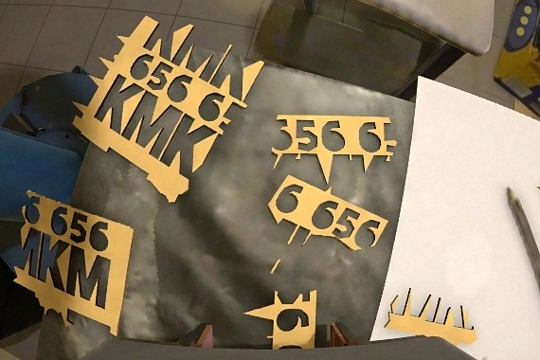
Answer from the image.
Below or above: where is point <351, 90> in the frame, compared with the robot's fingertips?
In the frame, point <351, 90> is above the robot's fingertips.

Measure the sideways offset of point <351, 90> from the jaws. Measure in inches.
2.2 inches right or so.

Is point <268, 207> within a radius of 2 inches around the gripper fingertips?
No

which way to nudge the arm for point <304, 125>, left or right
Pretty sure it's right.

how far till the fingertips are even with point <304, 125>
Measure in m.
That'd be 0.023 metres.

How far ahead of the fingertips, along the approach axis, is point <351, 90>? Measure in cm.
I'd say 2.3 centimetres.

